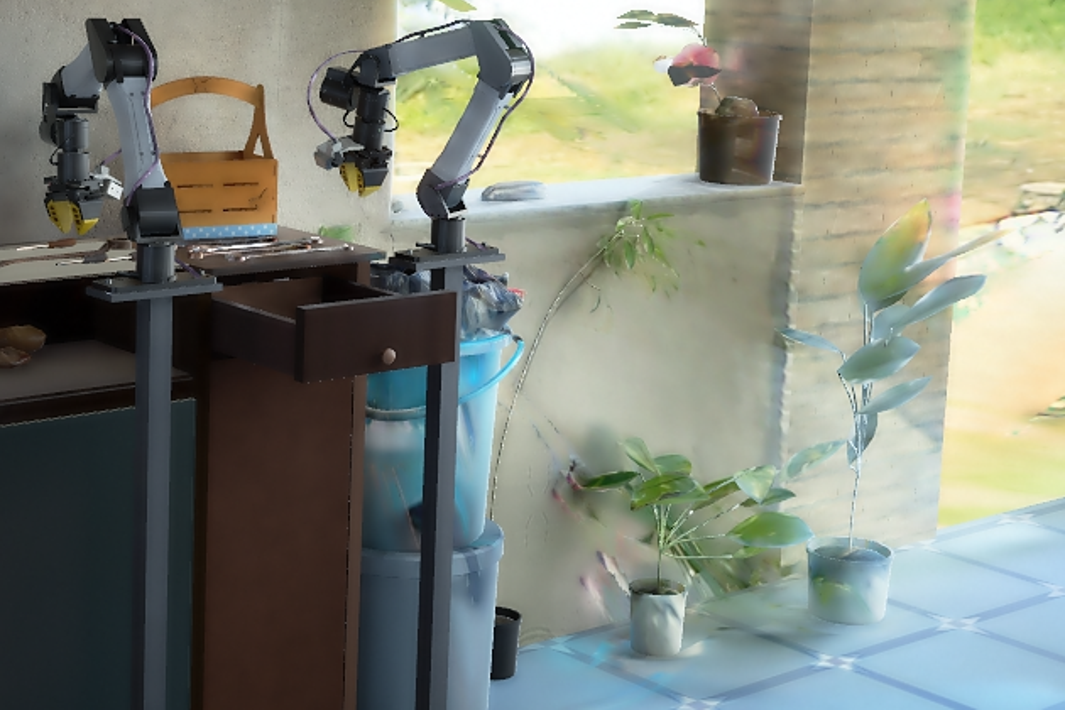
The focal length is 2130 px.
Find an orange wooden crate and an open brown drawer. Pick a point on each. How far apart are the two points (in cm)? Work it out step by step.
Orange wooden crate: pixel (252, 208), depth ≈ 407.3 cm
Open brown drawer: pixel (278, 338), depth ≈ 354.4 cm
Difference across the image ≈ 23.5 cm
Depth difference = 407.3 − 354.4 = 52.9 cm
Straight-line distance = √(difference across the image² + depth difference²) = √(23.5² + 52.9²) = 57.9 cm
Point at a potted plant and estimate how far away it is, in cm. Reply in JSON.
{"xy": [666, 604], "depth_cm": 478.5}
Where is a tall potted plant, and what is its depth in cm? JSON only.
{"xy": [790, 469], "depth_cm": 499.3}
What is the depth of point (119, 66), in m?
3.487
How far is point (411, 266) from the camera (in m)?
3.767
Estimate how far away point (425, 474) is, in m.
3.913
